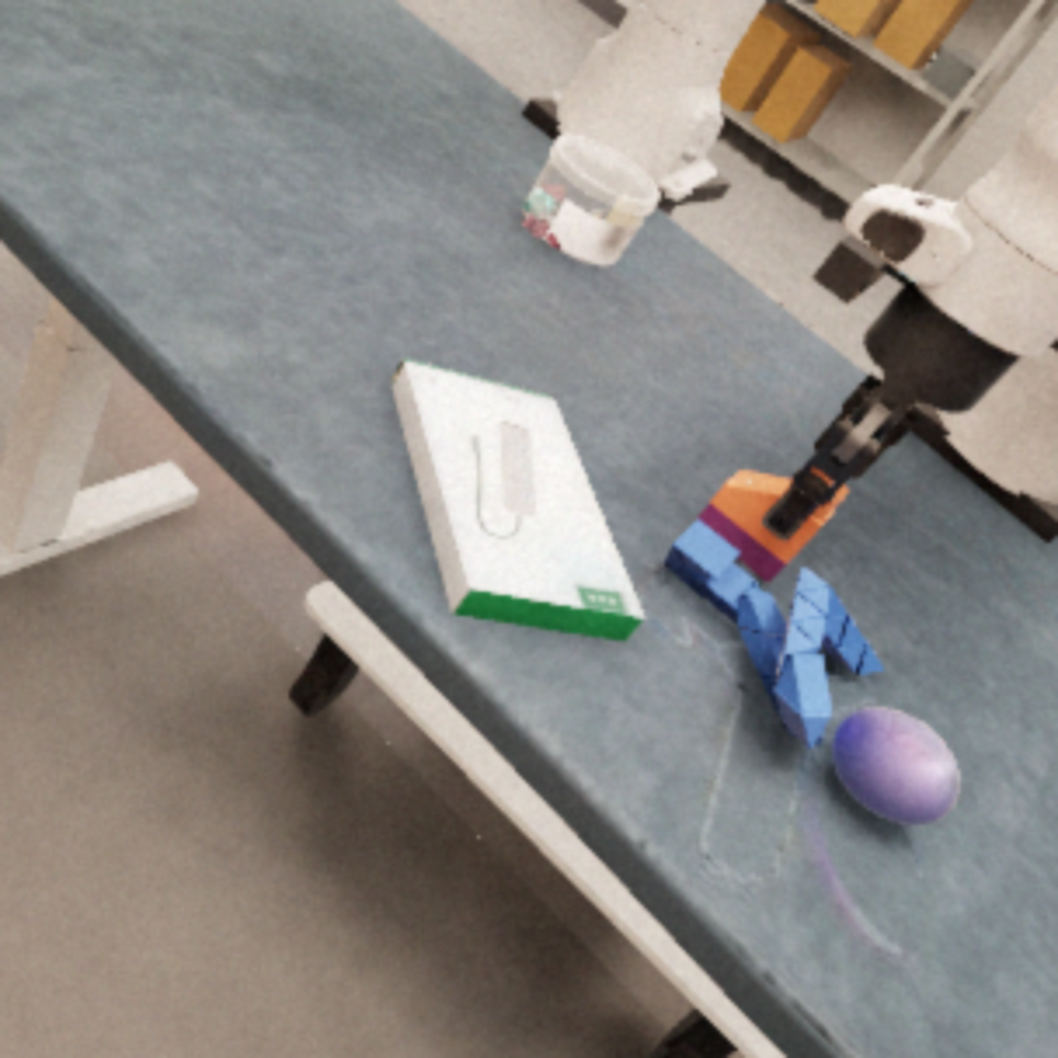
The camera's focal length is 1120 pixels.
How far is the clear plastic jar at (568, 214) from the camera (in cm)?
97.3
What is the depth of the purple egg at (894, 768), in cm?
59.3
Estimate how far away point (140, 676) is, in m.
1.417
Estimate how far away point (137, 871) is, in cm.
123.3
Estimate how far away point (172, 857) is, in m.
1.262
